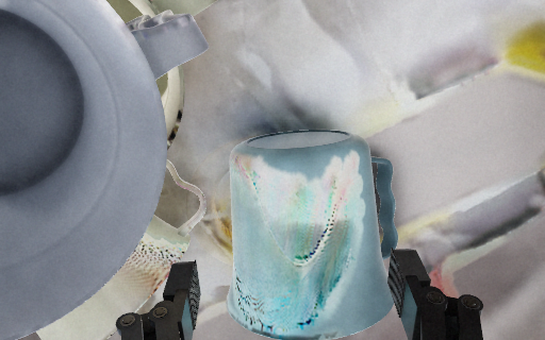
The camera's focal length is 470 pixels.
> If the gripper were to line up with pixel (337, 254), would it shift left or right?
right
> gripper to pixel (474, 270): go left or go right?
right
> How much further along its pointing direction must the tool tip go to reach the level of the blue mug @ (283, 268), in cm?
2.5
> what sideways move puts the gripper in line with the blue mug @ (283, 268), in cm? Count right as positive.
-0.2
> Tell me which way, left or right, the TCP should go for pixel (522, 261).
right
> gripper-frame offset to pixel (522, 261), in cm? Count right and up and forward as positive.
[15.9, -8.6, 10.2]
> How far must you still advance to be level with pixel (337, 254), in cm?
2.7
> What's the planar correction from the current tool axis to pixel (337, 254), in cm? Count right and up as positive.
[2.2, -1.6]
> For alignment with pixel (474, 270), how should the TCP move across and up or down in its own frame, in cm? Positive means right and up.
[12.7, -9.0]
